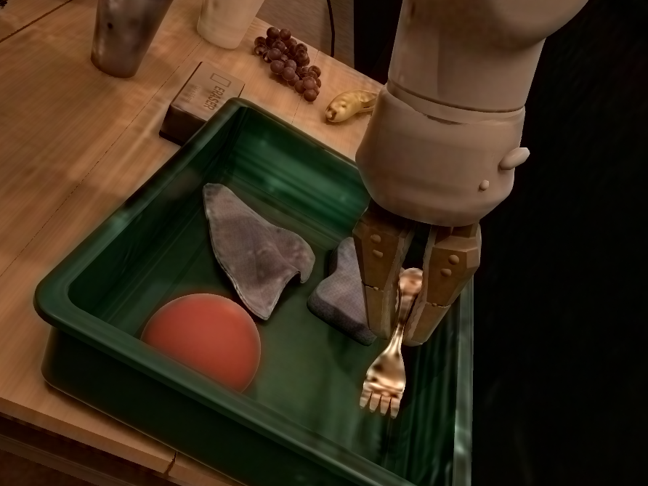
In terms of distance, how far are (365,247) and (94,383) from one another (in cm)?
17.9

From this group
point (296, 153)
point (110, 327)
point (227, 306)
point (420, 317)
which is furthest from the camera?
point (296, 153)

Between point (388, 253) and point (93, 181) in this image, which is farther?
point (93, 181)

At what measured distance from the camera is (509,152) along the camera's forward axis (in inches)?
14.13

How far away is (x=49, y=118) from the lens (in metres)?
0.581

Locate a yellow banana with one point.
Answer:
(333,111)

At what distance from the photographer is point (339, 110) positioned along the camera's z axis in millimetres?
834

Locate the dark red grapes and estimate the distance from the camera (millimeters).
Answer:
(279,62), 853 millimeters

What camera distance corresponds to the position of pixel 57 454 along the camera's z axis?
47.8 centimetres

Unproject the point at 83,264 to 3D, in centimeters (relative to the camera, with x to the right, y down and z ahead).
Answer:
(-13.4, 1.2, 36.3)

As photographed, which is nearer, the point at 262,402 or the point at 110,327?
the point at 110,327

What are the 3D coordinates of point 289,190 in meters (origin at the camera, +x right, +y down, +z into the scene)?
(-0.034, -0.051, 0.633)

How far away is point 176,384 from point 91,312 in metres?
0.120

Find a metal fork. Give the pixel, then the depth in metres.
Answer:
[383, 375], 0.418 metres

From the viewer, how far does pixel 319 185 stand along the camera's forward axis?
623 millimetres

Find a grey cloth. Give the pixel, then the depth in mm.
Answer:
(245,240), 553 mm

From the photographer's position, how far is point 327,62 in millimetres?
1014

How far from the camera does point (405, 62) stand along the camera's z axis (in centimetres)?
35.1

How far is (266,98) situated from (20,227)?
414mm

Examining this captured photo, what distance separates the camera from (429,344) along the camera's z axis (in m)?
0.528

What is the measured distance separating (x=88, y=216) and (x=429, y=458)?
0.312 m
